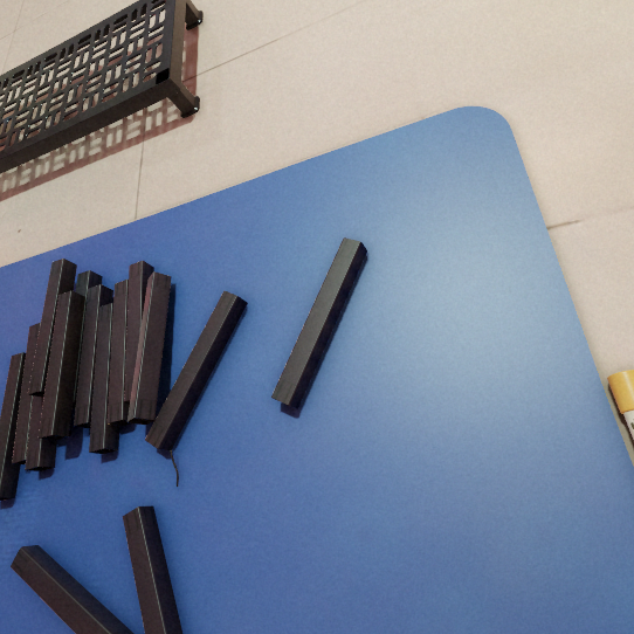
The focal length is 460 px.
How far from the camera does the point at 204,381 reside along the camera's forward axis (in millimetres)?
476

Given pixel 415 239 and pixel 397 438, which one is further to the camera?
pixel 415 239

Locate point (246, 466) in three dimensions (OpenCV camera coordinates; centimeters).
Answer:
(-6.6, 13.9, 43.2)

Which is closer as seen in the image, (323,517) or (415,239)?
(323,517)

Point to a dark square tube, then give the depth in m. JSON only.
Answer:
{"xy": [59, 415], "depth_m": 0.496}

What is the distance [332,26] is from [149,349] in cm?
47.8

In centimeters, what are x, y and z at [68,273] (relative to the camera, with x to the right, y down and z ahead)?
(-31.0, -5.5, 57.9)

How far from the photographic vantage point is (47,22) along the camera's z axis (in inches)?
37.50

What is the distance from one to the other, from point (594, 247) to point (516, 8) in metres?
0.30

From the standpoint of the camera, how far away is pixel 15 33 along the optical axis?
1.00m

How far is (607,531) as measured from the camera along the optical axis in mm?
310

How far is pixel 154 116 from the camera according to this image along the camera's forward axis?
0.69 m

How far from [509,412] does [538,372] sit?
3.9 centimetres

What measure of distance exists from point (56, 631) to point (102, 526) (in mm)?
98

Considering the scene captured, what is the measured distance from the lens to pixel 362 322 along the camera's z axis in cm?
43.4

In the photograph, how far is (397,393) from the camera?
0.40 m

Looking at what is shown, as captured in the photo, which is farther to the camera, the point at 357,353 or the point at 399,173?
the point at 399,173

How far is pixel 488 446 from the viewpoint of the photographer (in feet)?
1.17
